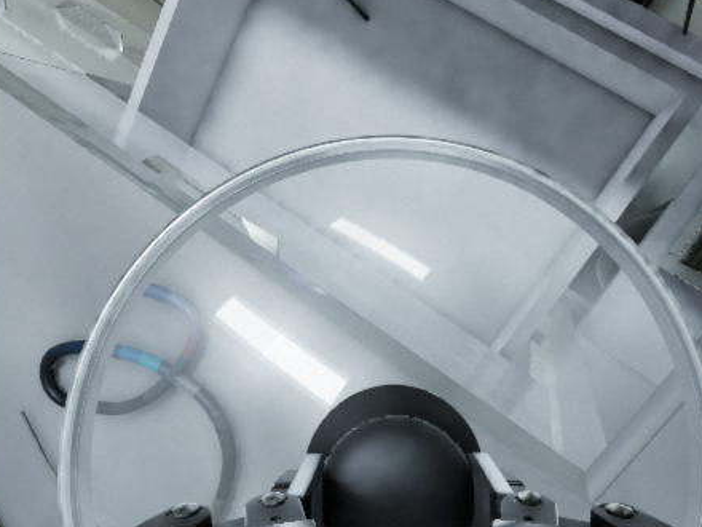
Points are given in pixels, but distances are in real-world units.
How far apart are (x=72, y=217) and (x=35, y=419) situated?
6.30 inches

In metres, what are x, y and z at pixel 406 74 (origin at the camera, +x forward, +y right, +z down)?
(0.627, 0.072, -0.236)

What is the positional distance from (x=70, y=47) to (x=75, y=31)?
0.144m

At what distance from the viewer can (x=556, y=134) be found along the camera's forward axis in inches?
22.50

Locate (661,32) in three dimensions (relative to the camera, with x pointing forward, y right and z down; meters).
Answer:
(0.399, 0.259, -0.191)

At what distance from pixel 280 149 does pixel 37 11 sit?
1.410 ft

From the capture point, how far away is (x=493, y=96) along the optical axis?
59.2cm

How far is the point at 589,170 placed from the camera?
56.2 cm

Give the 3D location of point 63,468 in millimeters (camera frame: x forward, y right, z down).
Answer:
(185, -104, 75)

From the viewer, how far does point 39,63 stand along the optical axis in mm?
566

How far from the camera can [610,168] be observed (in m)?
0.554

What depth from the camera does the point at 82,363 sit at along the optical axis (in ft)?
0.623

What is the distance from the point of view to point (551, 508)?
0.104 metres

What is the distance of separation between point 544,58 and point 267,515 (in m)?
0.597

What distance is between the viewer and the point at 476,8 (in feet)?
1.847

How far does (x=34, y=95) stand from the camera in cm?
37.2

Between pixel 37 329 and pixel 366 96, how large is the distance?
45.6cm

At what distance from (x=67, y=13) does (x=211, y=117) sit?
41.0 cm
